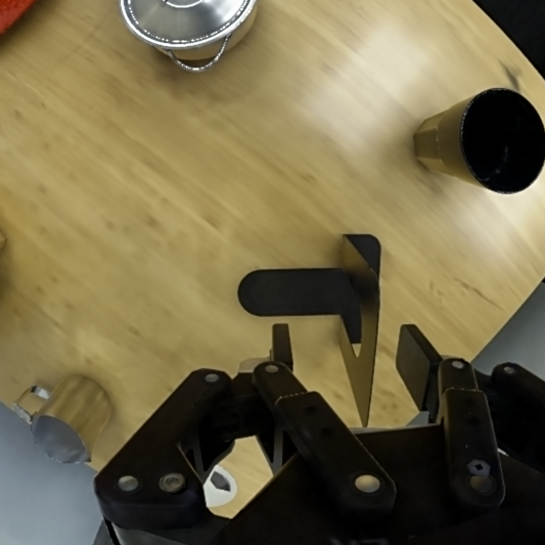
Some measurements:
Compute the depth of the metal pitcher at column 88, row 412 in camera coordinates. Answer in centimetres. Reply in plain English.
Roughly 38.6 centimeters from the viewpoint.

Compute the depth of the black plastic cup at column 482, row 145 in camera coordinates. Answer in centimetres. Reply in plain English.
Roughly 31.4 centimeters from the viewpoint.

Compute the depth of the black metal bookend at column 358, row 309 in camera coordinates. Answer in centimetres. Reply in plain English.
Roughly 40.3 centimeters from the viewpoint.

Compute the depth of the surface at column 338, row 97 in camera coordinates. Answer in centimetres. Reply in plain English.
Roughly 34.8 centimeters from the viewpoint.

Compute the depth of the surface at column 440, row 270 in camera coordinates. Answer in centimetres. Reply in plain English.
Roughly 39.3 centimeters from the viewpoint.

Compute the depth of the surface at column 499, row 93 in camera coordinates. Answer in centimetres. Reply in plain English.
Roughly 23.3 centimeters from the viewpoint.

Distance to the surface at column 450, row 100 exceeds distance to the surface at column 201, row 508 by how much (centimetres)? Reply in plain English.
Looks like 27.4 centimeters.

